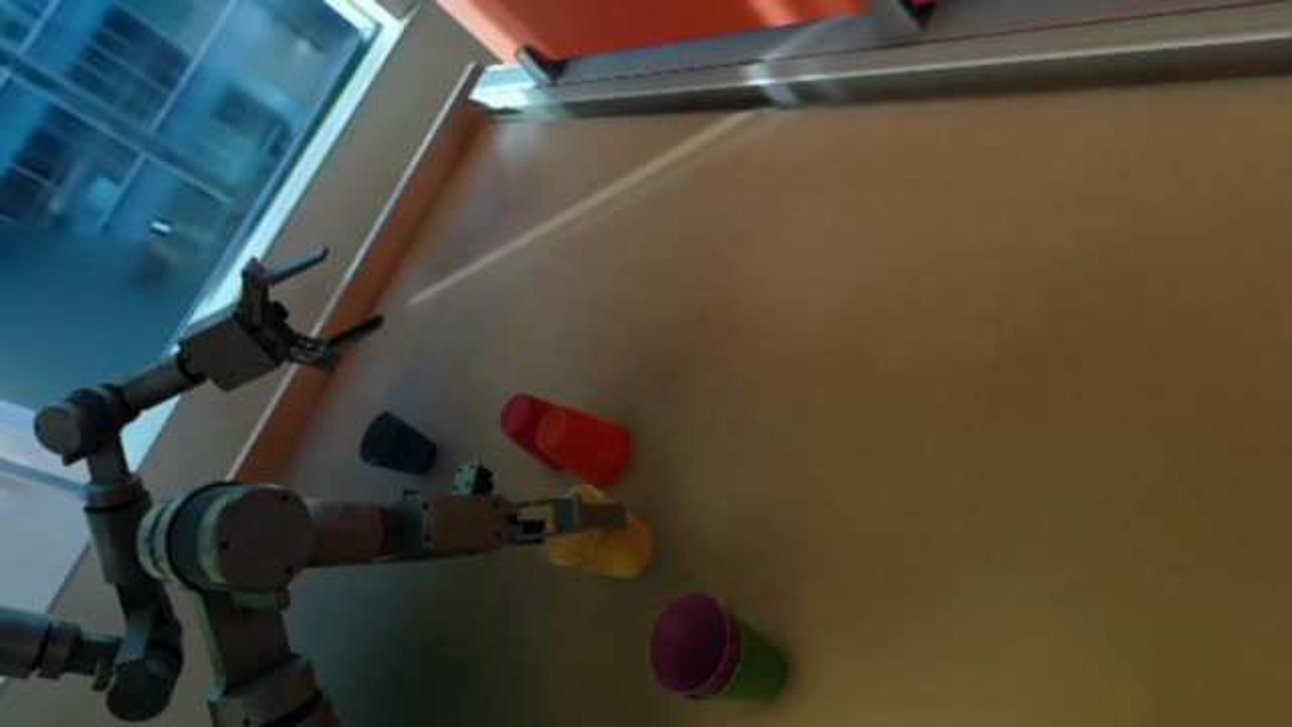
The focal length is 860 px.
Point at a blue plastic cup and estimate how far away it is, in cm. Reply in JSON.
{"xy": [404, 457], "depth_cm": 117.3}
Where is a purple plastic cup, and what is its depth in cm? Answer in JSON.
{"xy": [695, 645], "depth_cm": 71.1}
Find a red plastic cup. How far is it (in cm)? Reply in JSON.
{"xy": [598, 453], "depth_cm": 93.0}
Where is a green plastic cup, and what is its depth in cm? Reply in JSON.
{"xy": [760, 675], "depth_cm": 66.9}
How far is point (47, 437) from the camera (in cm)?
95.6
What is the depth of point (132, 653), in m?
0.979
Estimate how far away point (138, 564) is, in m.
1.035
